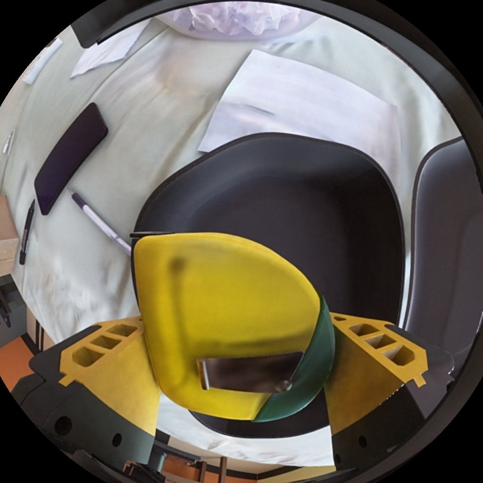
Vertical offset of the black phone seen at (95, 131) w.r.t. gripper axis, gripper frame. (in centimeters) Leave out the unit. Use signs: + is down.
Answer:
-13.7
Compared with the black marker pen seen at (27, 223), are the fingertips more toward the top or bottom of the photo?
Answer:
bottom
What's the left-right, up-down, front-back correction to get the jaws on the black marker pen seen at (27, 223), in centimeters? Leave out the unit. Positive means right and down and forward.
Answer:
[-36.0, -3.5, 10.6]
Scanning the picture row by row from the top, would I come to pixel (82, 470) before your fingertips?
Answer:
no
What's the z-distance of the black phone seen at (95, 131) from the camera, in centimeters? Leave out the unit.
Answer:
15.8
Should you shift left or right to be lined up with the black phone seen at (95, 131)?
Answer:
left
